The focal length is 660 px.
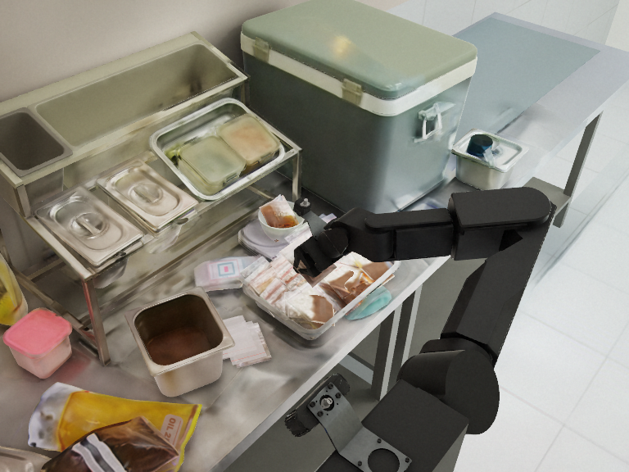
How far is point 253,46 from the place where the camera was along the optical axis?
162.6cm

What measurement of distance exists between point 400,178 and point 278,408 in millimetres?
663

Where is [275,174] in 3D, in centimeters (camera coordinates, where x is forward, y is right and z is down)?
(182.3, -10.7, -17.0)

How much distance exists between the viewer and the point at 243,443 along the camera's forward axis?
1.180 metres

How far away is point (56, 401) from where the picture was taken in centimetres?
113.4

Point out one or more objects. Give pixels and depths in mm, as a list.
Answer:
- steel sauce pan (170, 333): 1318 mm
- steel rack (72, 82): 1345 mm
- cooler box lid (359, 56): 1513 mm
- tray (251, 295): 1374 mm

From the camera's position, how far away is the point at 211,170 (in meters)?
1.338

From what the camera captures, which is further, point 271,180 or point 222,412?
point 271,180

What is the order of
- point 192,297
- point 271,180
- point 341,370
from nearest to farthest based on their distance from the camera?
point 192,297, point 271,180, point 341,370

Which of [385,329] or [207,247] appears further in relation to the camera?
[385,329]

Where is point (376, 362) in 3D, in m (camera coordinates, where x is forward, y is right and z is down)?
(1.972, 0.184, 0.376)

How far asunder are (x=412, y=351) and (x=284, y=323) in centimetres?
95.5

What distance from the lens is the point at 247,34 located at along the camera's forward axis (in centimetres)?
162.6

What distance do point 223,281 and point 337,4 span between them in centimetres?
82.1

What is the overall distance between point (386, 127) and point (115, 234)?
62.2 centimetres

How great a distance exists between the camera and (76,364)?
4.219 feet

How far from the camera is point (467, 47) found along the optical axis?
1580mm

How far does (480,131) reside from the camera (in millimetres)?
1858
